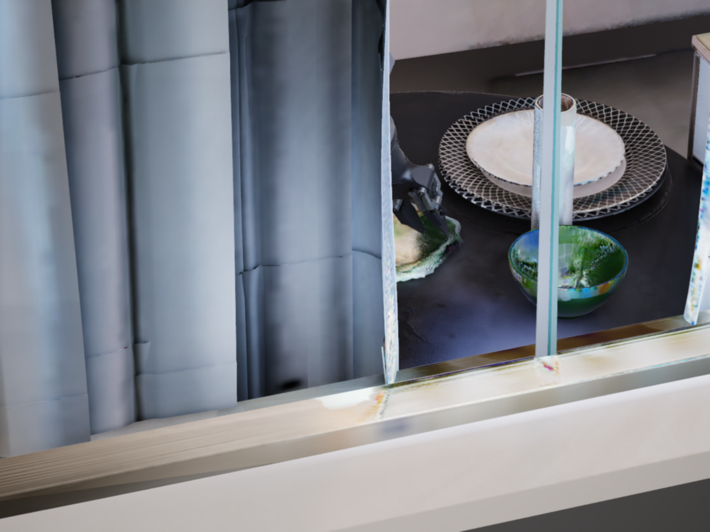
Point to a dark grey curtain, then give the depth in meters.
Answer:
(307, 84), 2.710 meters

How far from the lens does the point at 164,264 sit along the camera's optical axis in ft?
8.752

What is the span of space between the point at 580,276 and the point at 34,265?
798 mm

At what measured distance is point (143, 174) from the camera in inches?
102.85

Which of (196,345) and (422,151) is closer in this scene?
(196,345)

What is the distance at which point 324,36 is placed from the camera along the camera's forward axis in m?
2.684

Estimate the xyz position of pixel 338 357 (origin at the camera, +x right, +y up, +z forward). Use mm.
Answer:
(-17, -95, 2903)

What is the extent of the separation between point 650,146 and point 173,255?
913mm

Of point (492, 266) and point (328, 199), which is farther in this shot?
point (492, 266)

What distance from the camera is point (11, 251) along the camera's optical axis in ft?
8.471

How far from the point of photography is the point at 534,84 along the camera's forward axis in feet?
16.900

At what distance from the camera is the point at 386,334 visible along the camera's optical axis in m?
2.741

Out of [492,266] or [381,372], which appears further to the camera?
[492,266]

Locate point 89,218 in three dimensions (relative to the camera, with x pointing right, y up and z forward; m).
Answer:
(-0.249, 0.044, 2.609)

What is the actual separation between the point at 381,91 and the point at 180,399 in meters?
0.392

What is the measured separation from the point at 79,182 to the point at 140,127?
7.7 centimetres

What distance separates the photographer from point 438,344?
3.086 m

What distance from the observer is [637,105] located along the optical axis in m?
5.086
